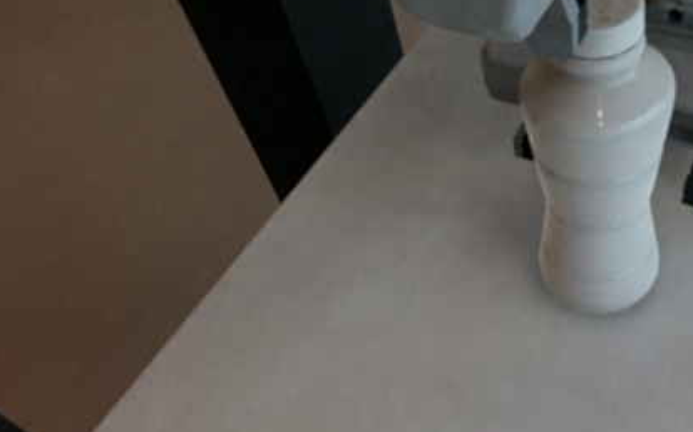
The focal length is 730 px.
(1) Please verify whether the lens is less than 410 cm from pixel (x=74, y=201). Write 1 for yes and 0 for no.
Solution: 1
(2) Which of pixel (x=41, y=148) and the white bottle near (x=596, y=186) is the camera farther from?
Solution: pixel (x=41, y=148)
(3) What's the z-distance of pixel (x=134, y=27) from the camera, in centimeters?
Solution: 208.9
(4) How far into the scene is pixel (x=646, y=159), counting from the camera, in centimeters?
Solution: 30.1
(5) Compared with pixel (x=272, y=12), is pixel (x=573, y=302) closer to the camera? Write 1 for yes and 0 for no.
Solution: 1
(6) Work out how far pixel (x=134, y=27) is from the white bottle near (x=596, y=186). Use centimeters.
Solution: 197.3
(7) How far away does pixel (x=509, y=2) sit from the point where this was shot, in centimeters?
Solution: 17.0
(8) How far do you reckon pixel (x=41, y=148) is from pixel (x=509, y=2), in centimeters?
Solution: 182.4
